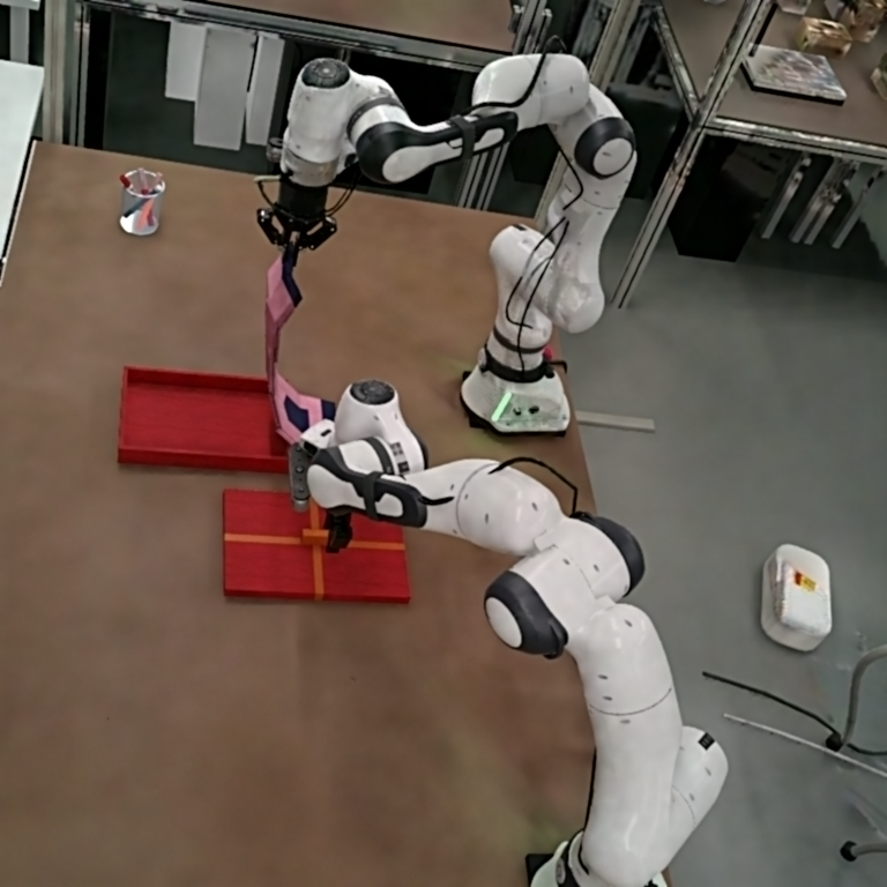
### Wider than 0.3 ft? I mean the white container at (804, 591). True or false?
true

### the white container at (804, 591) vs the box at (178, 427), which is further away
the white container

